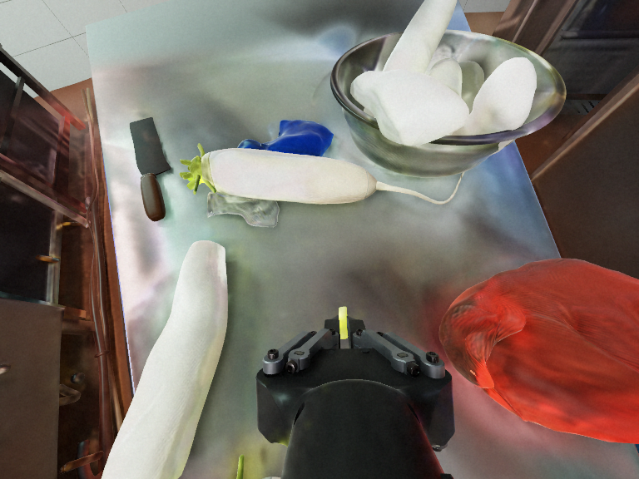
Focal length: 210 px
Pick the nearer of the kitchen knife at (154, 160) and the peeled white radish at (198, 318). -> The peeled white radish.
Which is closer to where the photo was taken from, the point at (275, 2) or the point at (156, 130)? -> The point at (156, 130).
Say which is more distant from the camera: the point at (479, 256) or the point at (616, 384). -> The point at (479, 256).
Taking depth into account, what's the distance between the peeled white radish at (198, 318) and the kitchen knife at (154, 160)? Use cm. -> Around 36.0 cm.
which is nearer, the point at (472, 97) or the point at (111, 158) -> The point at (472, 97).
